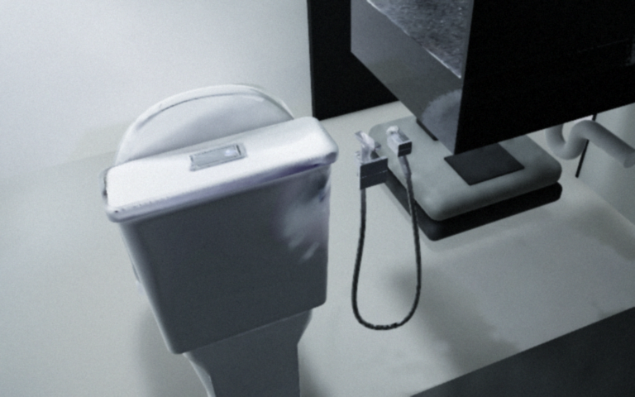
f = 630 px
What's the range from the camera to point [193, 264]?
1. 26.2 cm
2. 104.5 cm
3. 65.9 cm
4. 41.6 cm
2. 104.5 cm
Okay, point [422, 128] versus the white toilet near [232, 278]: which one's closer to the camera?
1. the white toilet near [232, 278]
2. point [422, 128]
1. the white toilet near [232, 278]
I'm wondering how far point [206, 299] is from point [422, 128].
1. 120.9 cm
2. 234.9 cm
1. 120.9 cm
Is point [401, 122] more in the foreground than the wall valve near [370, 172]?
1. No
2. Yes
1. No
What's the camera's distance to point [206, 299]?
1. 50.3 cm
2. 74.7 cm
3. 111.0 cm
3. 111.0 cm
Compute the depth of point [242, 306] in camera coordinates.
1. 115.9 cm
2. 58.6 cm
1. 115.9 cm
